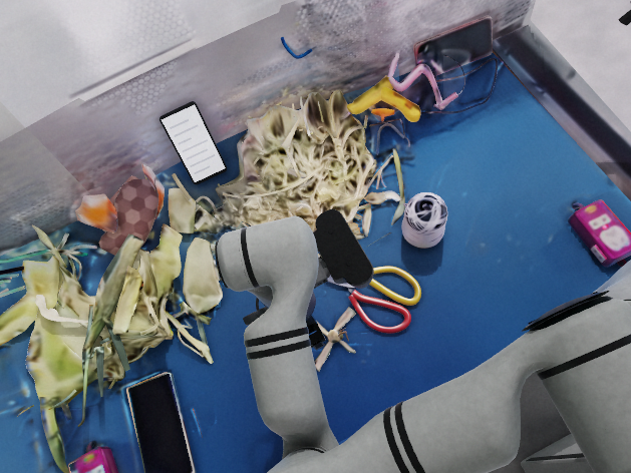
**Estimate the distance from the camera to the black phone at (x=175, y=467). A rough figure will do.**
about 0.84 m

**Let me know the depth of the spot at (x=613, y=223). A rough figure will do.**
about 0.90 m

**Length of the straight line joining the black phone at (x=175, y=467) and the spot at (x=374, y=119)? A rough figure will do.**
about 0.73 m

**i need the depth for the spot at (x=226, y=157)
A rough figure will do.**
about 1.07 m

**I'm wondering how far the spot at (x=421, y=44) is from the spot at (x=591, y=206). A rough figure will do.**
about 0.43 m

